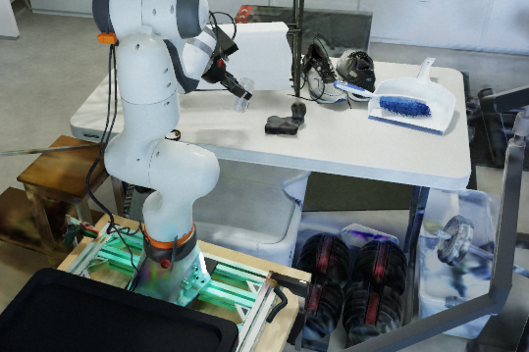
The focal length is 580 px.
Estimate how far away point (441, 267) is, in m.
2.167
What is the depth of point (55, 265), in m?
2.442
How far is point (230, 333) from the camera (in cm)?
111.0
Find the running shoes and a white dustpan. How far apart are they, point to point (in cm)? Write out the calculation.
Running shoes: pixel (332, 96), depth ~ 183.4 cm
White dustpan: pixel (435, 94), depth ~ 184.2 cm
Difference in the image plane ~ 32.9 cm
Depth difference = 184.2 - 183.4 = 0.8 cm
Total distance = sqrt(difference in the image plane**2 + depth difference**2) = sqrt(32.9**2 + 0.8**2) = 32.9 cm
